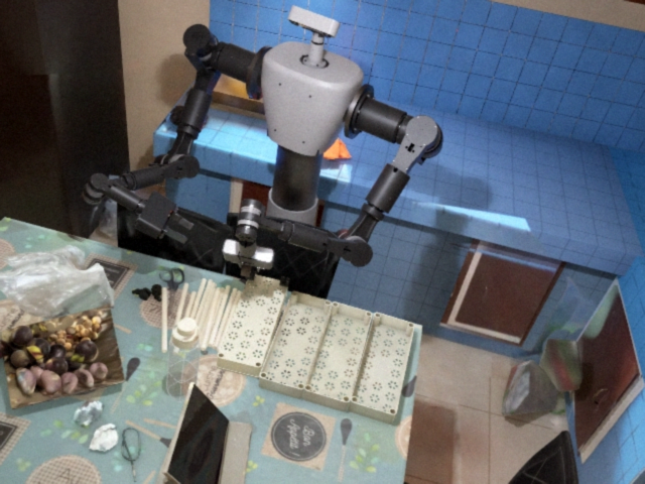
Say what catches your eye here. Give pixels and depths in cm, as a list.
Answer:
- pinkish sweet potato (52, 381): 170.0 cm
- crumpled clear plastic wrap (50, 290): 190.8 cm
- cream tray (299, 306): 211.1 cm

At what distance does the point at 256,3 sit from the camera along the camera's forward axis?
290.3cm

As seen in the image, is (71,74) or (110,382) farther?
(71,74)

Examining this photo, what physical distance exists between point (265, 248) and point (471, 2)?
5.171 ft

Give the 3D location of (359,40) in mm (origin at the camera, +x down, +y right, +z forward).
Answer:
(-904, 165, 2950)

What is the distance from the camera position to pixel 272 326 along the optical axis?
6.467ft

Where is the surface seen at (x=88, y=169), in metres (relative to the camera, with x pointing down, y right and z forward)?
(-0.336, -1.091, 3.055)

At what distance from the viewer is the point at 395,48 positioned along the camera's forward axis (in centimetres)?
295.2

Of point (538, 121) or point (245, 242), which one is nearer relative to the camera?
point (245, 242)

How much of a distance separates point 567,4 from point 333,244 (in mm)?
1675

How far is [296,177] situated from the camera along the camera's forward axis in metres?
2.212

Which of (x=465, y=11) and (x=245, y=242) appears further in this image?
(x=465, y=11)

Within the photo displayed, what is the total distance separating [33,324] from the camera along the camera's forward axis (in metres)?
1.857

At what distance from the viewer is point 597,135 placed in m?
3.092

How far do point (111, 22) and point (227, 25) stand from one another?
507 mm

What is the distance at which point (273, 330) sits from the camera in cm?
196.8

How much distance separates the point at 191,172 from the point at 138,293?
42.9 cm

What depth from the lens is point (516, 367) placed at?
2895mm
